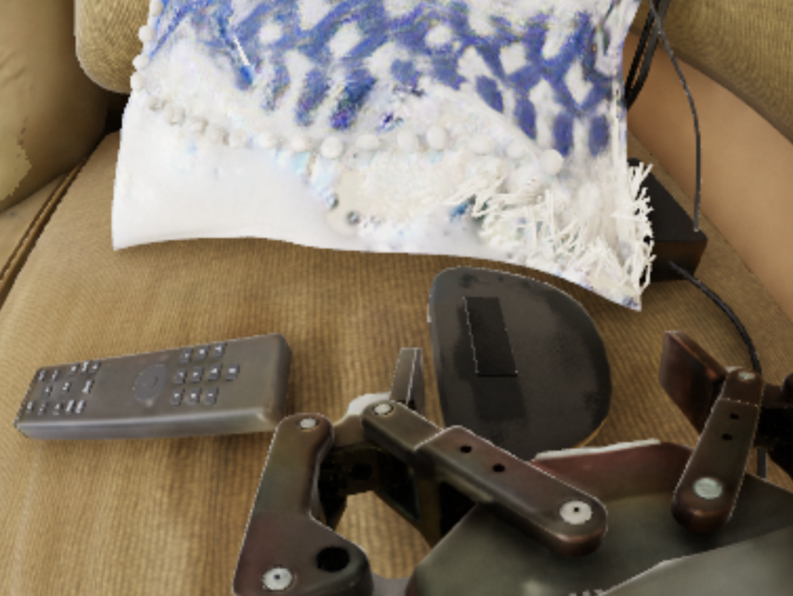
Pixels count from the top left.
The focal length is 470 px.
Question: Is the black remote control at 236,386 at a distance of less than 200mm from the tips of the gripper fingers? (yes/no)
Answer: Yes.

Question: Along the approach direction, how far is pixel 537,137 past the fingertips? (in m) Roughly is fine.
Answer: About 0.07m.

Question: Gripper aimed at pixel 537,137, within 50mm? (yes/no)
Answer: No.

